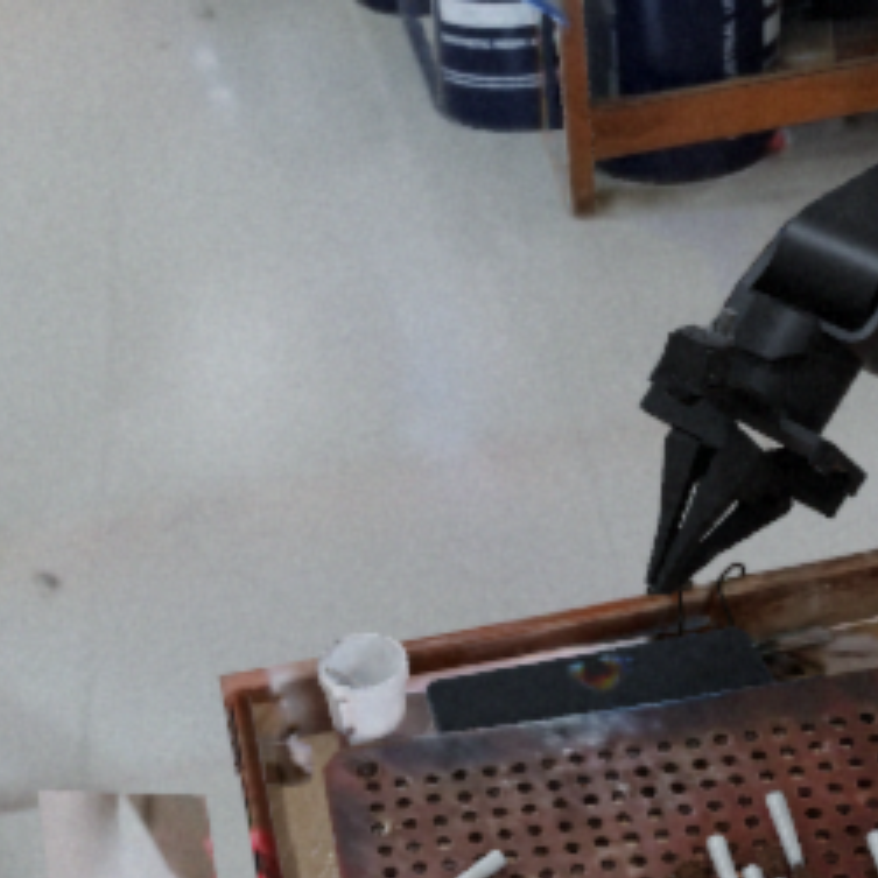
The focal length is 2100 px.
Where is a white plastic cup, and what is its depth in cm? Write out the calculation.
Position in the image: (358, 711)
Edges: (363, 634), (363, 738)
Size in the image = 738 - 634 = 104 px
True size: about 5.7 cm
Distance = focal length * true size / size in the image = 2100 * 5.7 / 104 = 115.1 cm
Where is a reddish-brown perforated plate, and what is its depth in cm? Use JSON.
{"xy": [463, 767], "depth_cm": 102.1}
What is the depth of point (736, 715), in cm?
102.0
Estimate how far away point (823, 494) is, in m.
1.032
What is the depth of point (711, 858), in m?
0.951
